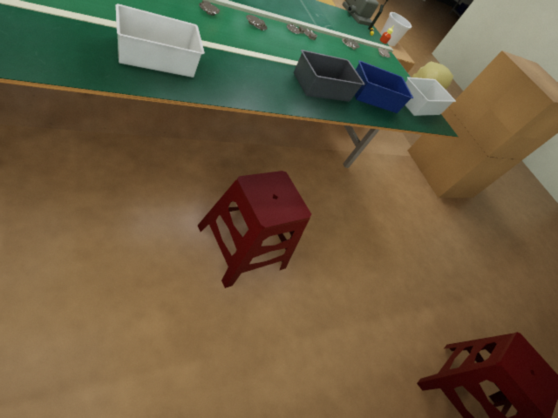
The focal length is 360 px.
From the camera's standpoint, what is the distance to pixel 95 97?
216.3 cm

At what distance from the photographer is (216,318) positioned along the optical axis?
65.59 inches

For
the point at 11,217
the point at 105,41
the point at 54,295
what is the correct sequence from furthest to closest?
the point at 11,217 → the point at 54,295 → the point at 105,41

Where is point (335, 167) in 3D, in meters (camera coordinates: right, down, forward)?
(0.425, -0.313, 2.723)

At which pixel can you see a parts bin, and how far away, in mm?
(159, 47), 1281 mm

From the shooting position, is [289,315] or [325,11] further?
[325,11]

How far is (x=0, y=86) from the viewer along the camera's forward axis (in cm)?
193.2

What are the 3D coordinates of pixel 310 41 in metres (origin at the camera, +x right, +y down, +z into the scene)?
(0.187, -0.986, 2.116)

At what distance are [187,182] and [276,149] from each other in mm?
765

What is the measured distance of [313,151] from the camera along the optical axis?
107.65 inches

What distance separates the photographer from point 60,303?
1442mm

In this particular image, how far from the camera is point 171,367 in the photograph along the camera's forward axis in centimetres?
147.0

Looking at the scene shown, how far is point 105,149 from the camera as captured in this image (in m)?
1.971

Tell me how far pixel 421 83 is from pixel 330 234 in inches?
41.71

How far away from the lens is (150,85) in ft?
4.262

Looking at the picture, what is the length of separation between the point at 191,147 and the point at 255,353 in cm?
128.1

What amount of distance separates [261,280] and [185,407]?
0.677 m

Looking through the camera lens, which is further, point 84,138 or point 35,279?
point 84,138
